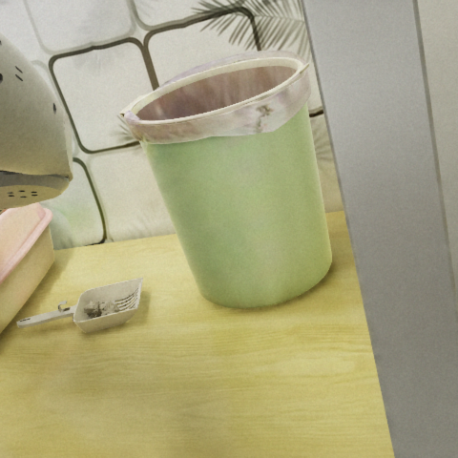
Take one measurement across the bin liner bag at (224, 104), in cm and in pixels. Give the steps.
Actual size ~ 25.3 cm
Edge pixels: (125, 119), (310, 92)
Size in the image = sqrt((310 - 125)**2 + (119 - 92)**2) = 187 px
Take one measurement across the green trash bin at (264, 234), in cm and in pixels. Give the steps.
Actual size ~ 22.0 cm
Edge pixels: (174, 230), (322, 195)
Size in the image = sqrt((322 - 174)**2 + (230 - 195)**2) = 152 px
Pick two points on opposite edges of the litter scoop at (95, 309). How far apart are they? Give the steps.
Actual size ~ 21.0 cm
Edge pixels: (20, 328), (140, 298)
Size in the image = sqrt((140 - 20)**2 + (328 - 298)**2) = 124 px
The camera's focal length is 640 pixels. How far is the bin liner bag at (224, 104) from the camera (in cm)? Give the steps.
Distance = focal length * actual size / size in the image = 640 * 25.3 / 187 = 86.6 cm
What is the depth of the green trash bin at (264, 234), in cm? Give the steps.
Distance = focal length * actual size / size in the image = 640 * 22.0 / 152 = 92.6 cm
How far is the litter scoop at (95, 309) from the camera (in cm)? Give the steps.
Distance = focal length * actual size / size in the image = 640 * 21.0 / 124 = 108.4 cm
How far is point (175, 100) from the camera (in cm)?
102.0
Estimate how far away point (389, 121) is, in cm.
37.6
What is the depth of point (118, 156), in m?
1.238
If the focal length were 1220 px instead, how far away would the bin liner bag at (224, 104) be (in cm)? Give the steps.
Distance = focal length * actual size / size in the image = 1220 * 25.3 / 187 = 165.1 cm
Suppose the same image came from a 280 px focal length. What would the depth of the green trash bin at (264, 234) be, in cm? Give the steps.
Distance = focal length * actual size / size in the image = 280 * 22.0 / 152 = 40.5 cm
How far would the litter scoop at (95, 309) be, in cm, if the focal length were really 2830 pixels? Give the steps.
Distance = focal length * actual size / size in the image = 2830 * 21.0 / 124 = 479.3 cm
